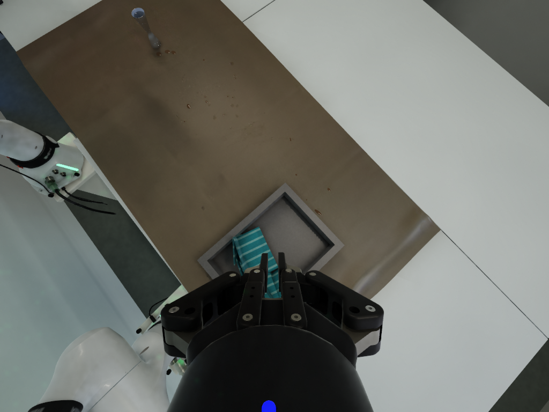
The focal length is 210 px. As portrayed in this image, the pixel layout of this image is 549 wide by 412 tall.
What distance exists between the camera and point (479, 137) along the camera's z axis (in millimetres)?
794

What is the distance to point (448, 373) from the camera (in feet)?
2.13

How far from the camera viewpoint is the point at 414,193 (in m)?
0.75

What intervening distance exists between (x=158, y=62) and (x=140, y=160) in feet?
1.37

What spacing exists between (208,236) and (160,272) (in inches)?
37.46

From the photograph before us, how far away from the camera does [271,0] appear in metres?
0.89

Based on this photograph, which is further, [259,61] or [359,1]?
[359,1]

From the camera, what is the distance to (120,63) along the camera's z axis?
0.83m

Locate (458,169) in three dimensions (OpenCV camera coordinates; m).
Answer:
(0.685, -0.137, 0.770)

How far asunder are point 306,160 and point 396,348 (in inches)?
27.06

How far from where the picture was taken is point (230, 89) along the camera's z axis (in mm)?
813

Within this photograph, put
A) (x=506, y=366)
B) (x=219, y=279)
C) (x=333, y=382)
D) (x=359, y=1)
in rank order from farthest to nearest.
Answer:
(x=359, y=1) → (x=506, y=366) → (x=219, y=279) → (x=333, y=382)

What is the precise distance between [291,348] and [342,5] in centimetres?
126.8

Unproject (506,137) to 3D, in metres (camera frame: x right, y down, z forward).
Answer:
(0.896, -0.266, 0.796)

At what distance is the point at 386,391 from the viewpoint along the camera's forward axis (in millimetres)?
639

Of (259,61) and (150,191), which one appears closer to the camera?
(150,191)

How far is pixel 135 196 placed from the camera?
73.3 centimetres

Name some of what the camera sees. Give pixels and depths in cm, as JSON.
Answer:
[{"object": "hourglass-shaped container", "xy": [143, 22], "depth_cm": 74.6}]
